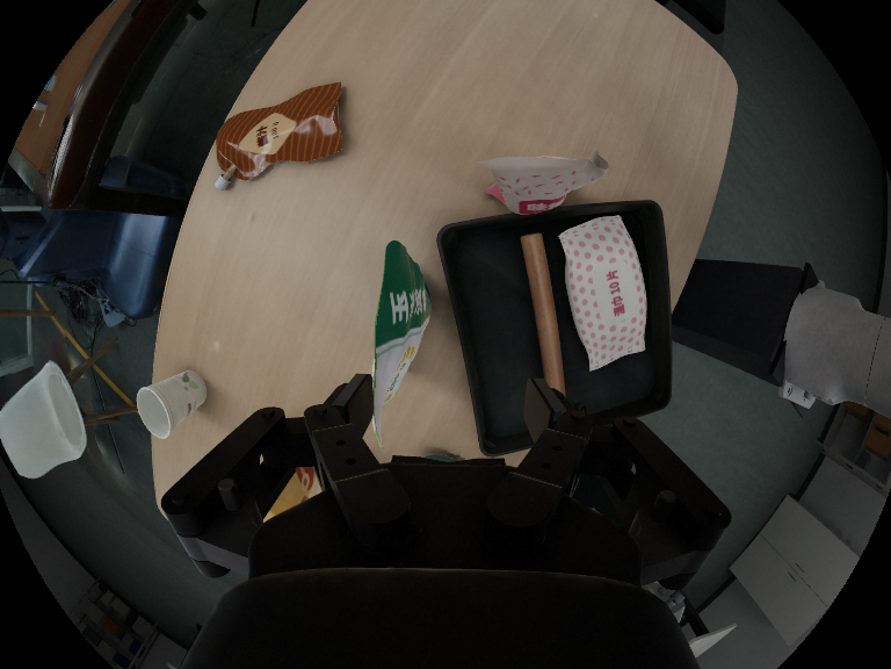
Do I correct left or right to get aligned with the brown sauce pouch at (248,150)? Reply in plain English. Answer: Should be left.
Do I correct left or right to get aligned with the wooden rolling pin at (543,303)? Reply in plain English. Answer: Should be right.
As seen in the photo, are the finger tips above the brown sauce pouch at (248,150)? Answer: No.
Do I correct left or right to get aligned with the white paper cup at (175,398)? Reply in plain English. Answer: Should be left.
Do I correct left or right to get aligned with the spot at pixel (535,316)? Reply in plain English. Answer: Should be right.
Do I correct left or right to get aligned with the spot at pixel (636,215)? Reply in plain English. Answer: Should be right.
